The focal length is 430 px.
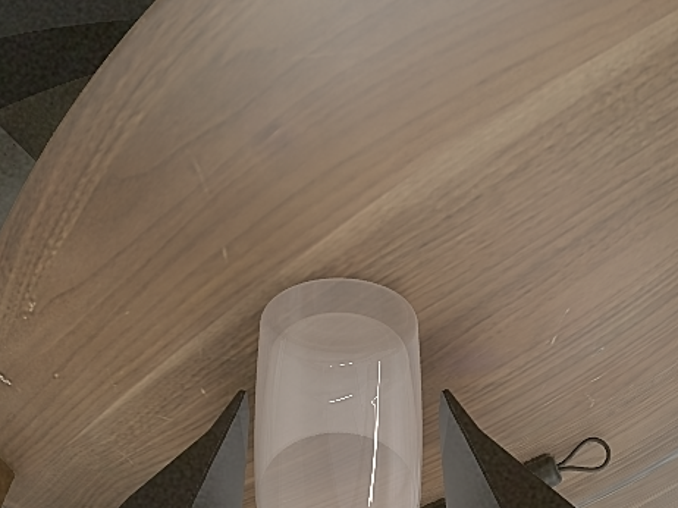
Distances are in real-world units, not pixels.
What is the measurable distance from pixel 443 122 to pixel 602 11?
0.077 m

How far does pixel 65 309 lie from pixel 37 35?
1.509 ft

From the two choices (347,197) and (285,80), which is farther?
(347,197)

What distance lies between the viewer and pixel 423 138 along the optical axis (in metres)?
0.147

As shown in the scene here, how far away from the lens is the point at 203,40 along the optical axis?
0.128 meters

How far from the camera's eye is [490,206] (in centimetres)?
16.0

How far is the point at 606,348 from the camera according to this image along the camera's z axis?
0.656 ft

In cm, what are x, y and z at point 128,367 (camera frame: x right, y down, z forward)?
(-11.4, 5.8, 20.4)

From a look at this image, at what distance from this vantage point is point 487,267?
174 mm

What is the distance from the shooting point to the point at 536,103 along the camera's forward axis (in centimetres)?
13.8

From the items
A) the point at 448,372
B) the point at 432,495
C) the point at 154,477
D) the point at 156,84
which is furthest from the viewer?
the point at 432,495

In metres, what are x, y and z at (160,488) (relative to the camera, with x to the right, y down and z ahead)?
(-0.049, 0.061, 0.095)

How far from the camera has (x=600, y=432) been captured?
242mm

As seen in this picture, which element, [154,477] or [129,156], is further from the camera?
[129,156]

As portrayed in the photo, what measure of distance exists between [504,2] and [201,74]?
0.104 metres

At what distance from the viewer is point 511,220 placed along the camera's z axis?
163mm

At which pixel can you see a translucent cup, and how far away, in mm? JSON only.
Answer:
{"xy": [364, 364], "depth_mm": 125}

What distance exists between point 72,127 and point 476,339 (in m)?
0.200
